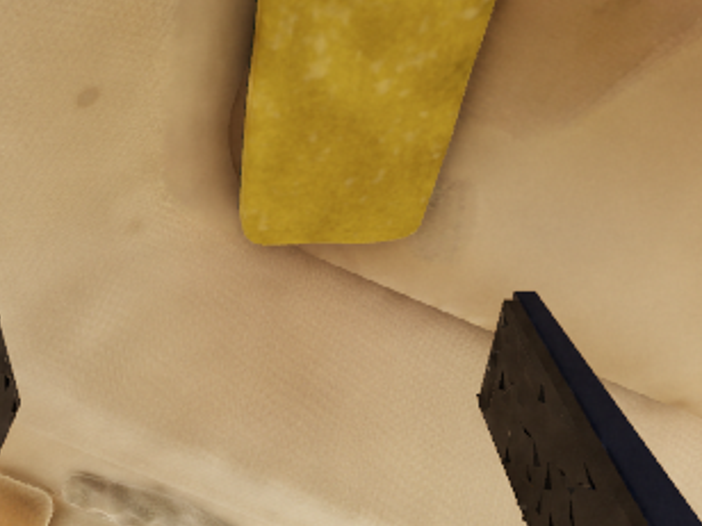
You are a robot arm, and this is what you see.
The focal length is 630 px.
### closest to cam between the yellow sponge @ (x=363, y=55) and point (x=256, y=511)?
the yellow sponge @ (x=363, y=55)

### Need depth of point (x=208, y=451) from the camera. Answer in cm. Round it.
around 25 centimetres

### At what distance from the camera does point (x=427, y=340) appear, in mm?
around 310 millimetres

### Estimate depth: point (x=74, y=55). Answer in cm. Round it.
around 17 centimetres

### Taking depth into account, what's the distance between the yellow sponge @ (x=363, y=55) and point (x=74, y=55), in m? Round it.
around 0.09 metres

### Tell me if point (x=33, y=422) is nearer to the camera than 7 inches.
no

